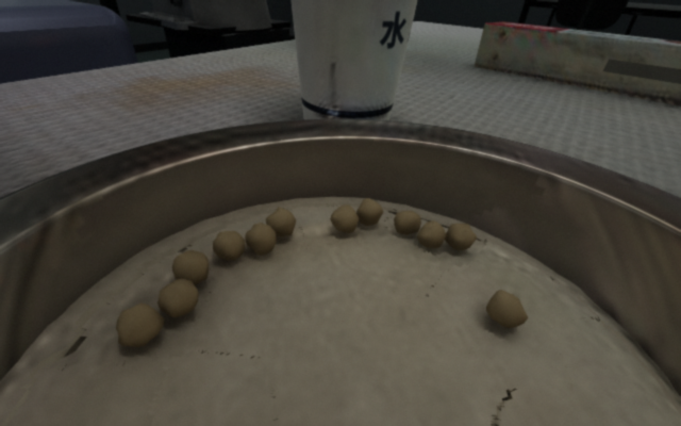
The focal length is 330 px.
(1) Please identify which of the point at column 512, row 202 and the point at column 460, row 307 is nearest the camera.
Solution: The point at column 460, row 307 is closer.
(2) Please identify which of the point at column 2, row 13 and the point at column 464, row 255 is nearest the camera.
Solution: The point at column 464, row 255 is closer.
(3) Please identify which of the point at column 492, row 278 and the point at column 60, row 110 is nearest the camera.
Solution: The point at column 492, row 278 is closer.
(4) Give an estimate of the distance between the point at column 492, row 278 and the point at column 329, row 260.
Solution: Just about 1.4 inches.
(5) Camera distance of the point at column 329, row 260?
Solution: Roughly 2.9 inches.
